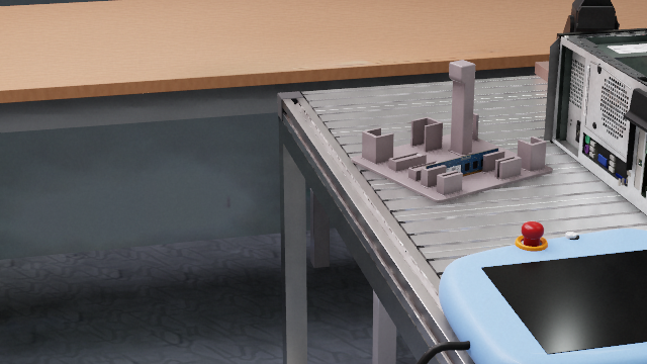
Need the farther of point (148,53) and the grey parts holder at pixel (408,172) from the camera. point (148,53)
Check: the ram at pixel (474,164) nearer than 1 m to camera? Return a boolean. false
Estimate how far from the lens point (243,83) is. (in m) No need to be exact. about 2.3 m
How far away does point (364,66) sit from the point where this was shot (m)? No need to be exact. about 2.4 m
